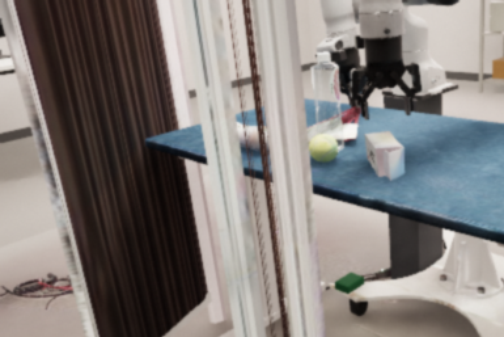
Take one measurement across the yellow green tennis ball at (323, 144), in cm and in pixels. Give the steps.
Actual span ≈ 6.3 cm
Opposite edges: (323, 133), (323, 162)
Span in the image = 162 − 133 = 29 px
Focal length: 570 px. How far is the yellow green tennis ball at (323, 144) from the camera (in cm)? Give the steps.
Depth = focal length × actual span / span in the image = 570 × 6.3 / 29 = 123.8 cm
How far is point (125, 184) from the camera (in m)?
1.560
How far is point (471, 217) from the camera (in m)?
0.964
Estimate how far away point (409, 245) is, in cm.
206.7
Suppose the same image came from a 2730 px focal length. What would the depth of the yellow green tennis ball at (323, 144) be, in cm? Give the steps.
Depth = focal length × actual span / span in the image = 2730 × 6.3 / 29 = 593.1 cm
